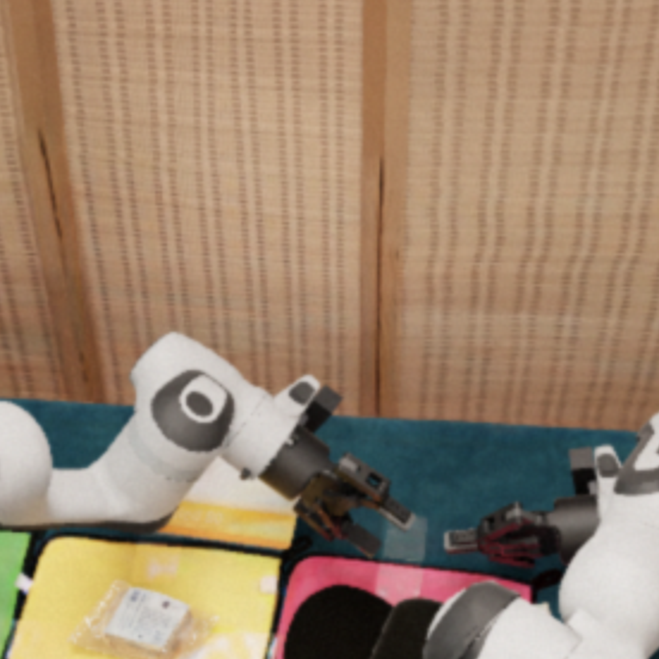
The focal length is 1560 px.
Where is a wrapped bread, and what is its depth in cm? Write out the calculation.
Location: (115, 624)
Endpoints: (95, 604), (193, 653)
Apparent size = sqrt((193 - 95)^2 + (653 - 604)^2) = 110 px
Physical size ≈ 12.7 cm
Depth = focal length * physical size / apparent size = 1560 * 12.7 / 110 = 180.1 cm
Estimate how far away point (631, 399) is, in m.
2.171
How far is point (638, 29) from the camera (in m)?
1.708
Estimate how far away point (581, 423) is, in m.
2.211
